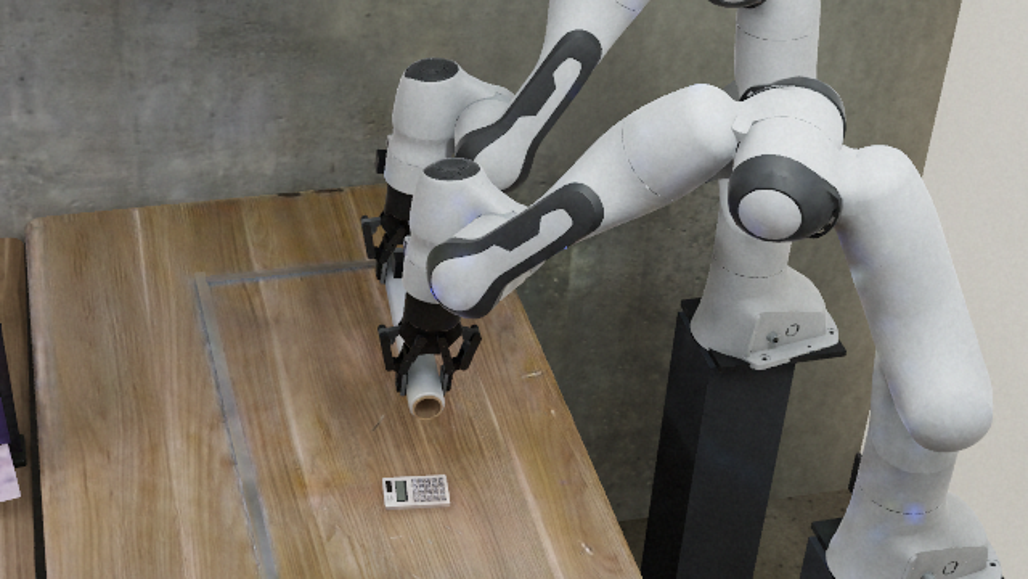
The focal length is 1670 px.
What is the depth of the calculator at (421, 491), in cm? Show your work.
Actual size ≈ 8.4 cm
Opposite edges: (384, 494), (447, 490)
Apparent size = √((447 − 384)² + (494 − 490)²) = 63 px
Distance from the camera = focal length × actual size / apparent size = 1670 × 8.4 / 63 = 222.7 cm
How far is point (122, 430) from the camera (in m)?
2.29
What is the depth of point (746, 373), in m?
2.50
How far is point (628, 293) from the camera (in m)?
3.11
